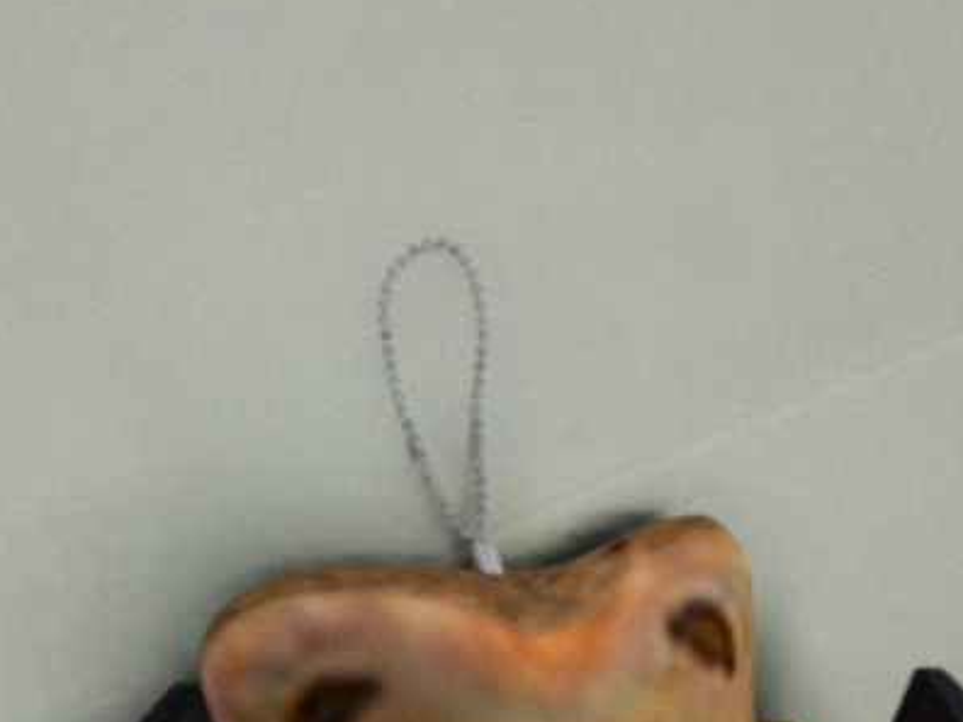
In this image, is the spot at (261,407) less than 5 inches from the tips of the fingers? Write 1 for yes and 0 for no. 1
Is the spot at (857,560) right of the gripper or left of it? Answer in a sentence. The spot at (857,560) lies to the gripper's right.
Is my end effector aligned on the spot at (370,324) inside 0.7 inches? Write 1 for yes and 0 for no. 0
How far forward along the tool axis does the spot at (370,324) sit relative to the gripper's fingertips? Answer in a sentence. Along the tool axis, the spot at (370,324) sits beyond the tool tip by 2.0 inches.
